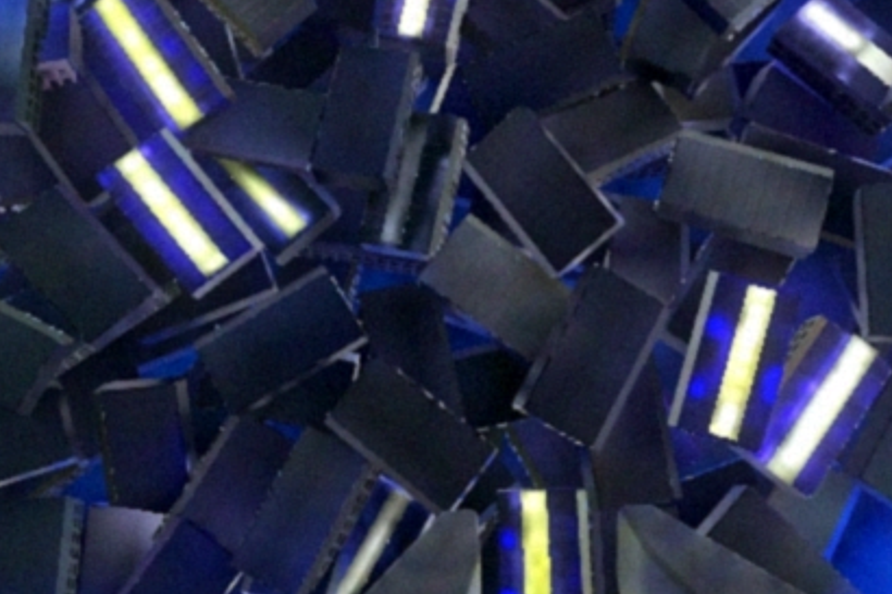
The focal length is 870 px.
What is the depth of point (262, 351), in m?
0.12
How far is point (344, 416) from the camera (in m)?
0.12
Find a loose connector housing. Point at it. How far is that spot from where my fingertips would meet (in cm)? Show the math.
Where the fingertips would meet: pixel (547, 549), depth ≈ 10.7 cm
Loose connector housing: pixel (529, 573), depth ≈ 11.4 cm
Ahead = object depth - fingertip depth = 11.4 - 10.7 = 0.7 cm
Right of the fingertips ≈ -0.2 cm
Down from the fingertips ≈ 0.5 cm
Straight-line distance = √(ahead² + right² + down²) = √(0.7² + (-0.2)² + 0.5²) = 0.9 cm
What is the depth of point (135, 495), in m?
0.12
